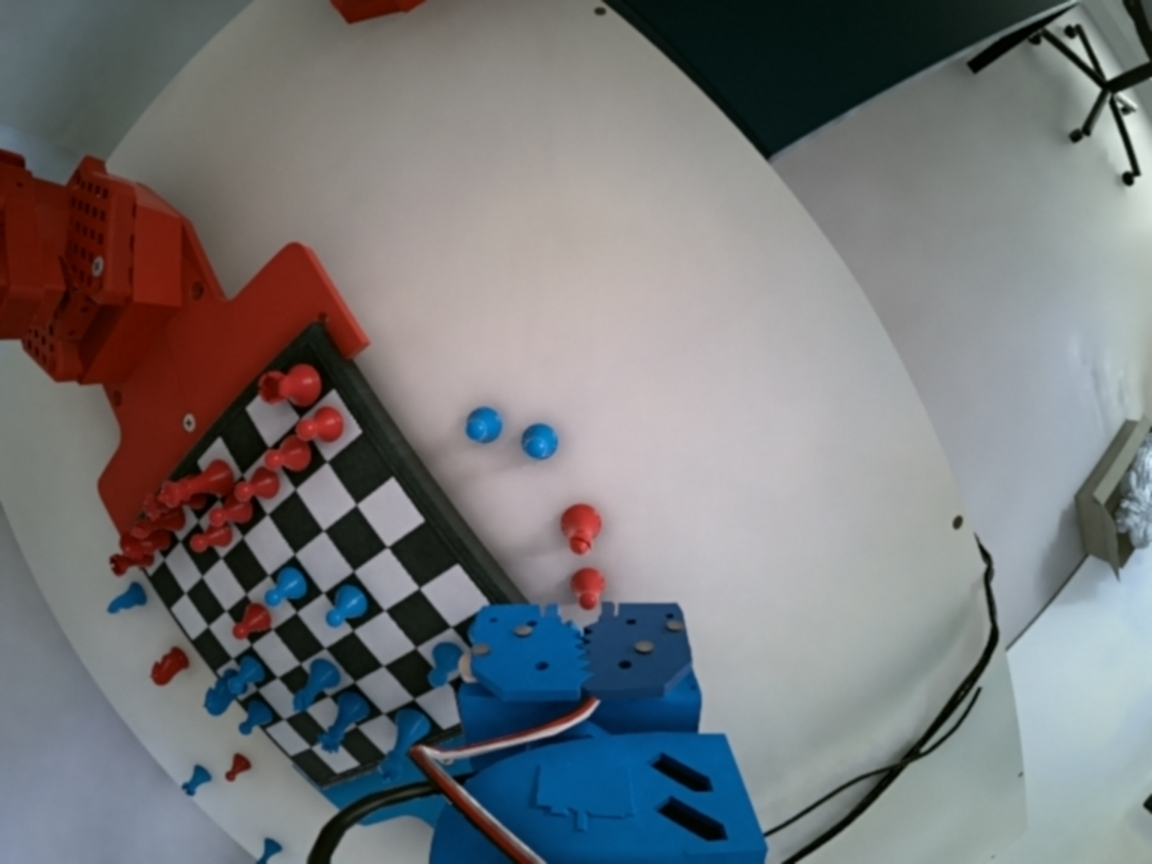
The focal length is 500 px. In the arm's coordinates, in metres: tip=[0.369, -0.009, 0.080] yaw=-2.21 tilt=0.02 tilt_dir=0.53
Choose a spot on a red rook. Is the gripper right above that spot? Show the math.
Red rook: pixel (309, 386)
Going straight down, the gripper lands at: (562, 584)
Error right in the picture: about -0.100 m
Error up in the picture: about 0.088 m
Picture right, in the arm's axes = (cos(yaw), sin(yaw)) = (cos(-2.21), sin(-2.21)) = (-0.597, -0.803)
Picture up, in the arm's axes = (-sin(yaw), cos(yaw)) = (0.803, -0.597)
Move = error right * picture right + error up * picture up = -0.100 * (-0.597, -0.803) + 0.088 * (0.803, -0.597) = (0.130, 0.028) m
Target = tip + move = (0.369, -0.009) + (0.130, 0.028) = (0.499, 0.019) m
Distance to move = sqrt(0.130^2 + 0.028^2) = 0.133 m
Lined up (within 0.02 m)? 0.133 >= 0.02, so no
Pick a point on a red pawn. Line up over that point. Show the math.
Red pawn: pixel (585, 579)
Going straight down, the gripper lands at: (562, 584)
Error right in the picture: about 0.009 m
Error up in the picture: about 0.006 m
Picture right, in the arm's axes = (cos(yaw), sin(yaw)) = (cos(-2.21), sin(-2.21)) = (-0.597, -0.803)
Picture up, in the arm's axes = (-sin(yaw), cos(yaw)) = (0.803, -0.597)
Move = error right * picture right + error up * picture up = 0.009 * (-0.597, -0.803) + 0.006 * (0.803, -0.597) = (-0.001, -0.011) m
Target = tip + move = (0.369, -0.009) + (-0.001, -0.011) = (0.368, -0.020) m
Distance to move = sqrt((-0.001)^2 + (-0.011)^2) = 0.011 m
Lined up before the move (within 0.02 m)? 0.011 < 0.02, so yes
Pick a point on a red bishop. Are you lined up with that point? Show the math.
Red bishop: pixel (578, 527)
Going straight down, the gripper lands at: (562, 584)
Error right in the picture: about 0.006 m
Error up in the picture: about 0.032 m
Picture right, in the arm's axes = (cos(yaw), sin(yaw)) = (cos(-2.21), sin(-2.21)) = (-0.597, -0.803)
Picture up, in the arm's axes = (-sin(yaw), cos(yaw)) = (0.803, -0.597)
Move = error right * picture right + error up * picture up = 0.006 * (-0.597, -0.803) + 0.032 * (0.803, -0.597) = (0.022, -0.024) m
Target = tip + move = (0.369, -0.009) + (0.022, -0.024) = (0.391, -0.033) m
Distance to move = sqrt(0.022^2 + (-0.024)^2) = 0.033 m
Lined up (within 0.02 m)? 0.033 >= 0.02, so no
